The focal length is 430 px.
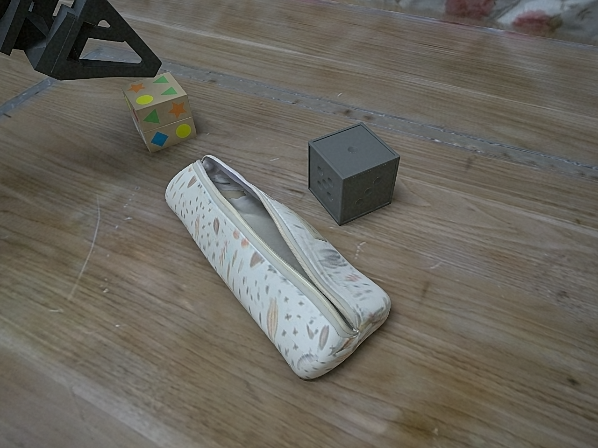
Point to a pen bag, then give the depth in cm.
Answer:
(216, 201), 31.9 cm

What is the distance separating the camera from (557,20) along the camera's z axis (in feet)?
1.83

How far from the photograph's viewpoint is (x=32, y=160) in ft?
1.40

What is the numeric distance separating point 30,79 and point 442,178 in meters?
0.50

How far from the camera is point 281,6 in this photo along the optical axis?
662 millimetres

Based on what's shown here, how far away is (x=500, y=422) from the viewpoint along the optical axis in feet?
0.84

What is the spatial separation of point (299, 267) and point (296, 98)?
9.36 inches

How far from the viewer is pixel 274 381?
27.4 centimetres

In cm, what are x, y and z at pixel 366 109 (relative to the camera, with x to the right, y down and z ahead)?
(7.5, -12.6, 47.3)

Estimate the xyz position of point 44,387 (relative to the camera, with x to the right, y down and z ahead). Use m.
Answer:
(-0.162, 0.104, 0.275)

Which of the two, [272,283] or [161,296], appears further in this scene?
[161,296]

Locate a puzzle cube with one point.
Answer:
[160,129]

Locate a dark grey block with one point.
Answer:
(339, 177)

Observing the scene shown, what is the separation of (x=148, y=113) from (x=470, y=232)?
305 millimetres

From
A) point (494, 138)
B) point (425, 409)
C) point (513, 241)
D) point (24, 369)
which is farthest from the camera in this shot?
point (494, 138)

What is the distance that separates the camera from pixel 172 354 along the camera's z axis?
288mm

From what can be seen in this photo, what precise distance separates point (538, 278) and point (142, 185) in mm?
341

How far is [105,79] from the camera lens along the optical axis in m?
0.53

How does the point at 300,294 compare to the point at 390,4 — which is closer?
the point at 300,294

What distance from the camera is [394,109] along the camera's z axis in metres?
0.47
